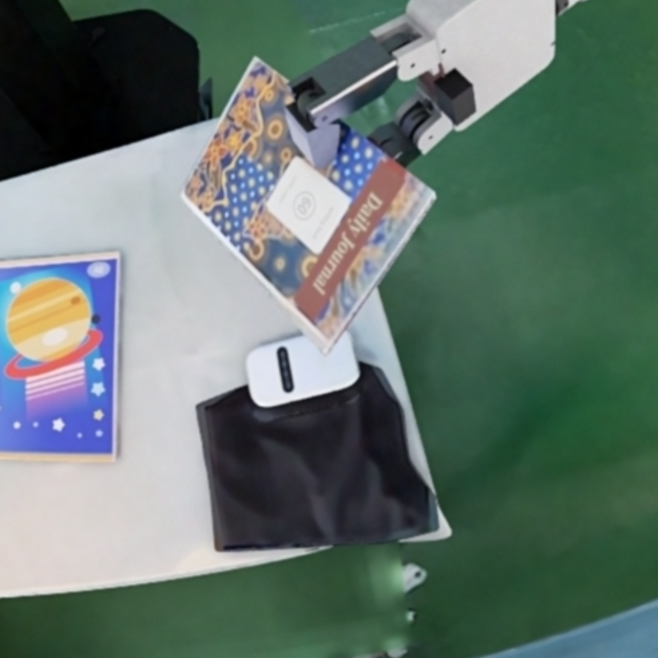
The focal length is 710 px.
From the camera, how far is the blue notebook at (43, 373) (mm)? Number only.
714
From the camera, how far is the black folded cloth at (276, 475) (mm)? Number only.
674
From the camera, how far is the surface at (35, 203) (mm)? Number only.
773
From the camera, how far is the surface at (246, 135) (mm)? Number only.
605
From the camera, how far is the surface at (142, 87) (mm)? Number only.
1352
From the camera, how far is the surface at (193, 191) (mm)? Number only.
645
